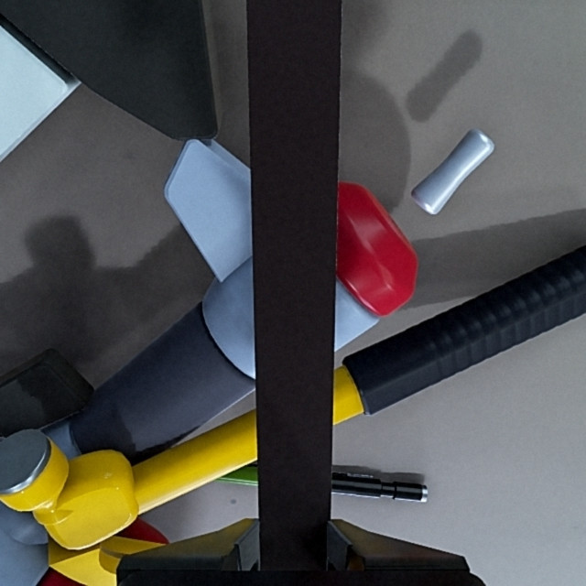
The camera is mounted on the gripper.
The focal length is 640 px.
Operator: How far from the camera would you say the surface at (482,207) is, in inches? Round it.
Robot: 11
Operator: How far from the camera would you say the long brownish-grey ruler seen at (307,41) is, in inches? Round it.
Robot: 6
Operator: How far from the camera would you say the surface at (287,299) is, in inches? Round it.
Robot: 7
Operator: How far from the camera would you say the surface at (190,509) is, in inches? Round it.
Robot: 14
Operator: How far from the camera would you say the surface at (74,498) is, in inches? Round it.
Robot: 10
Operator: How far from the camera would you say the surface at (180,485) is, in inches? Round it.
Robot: 11
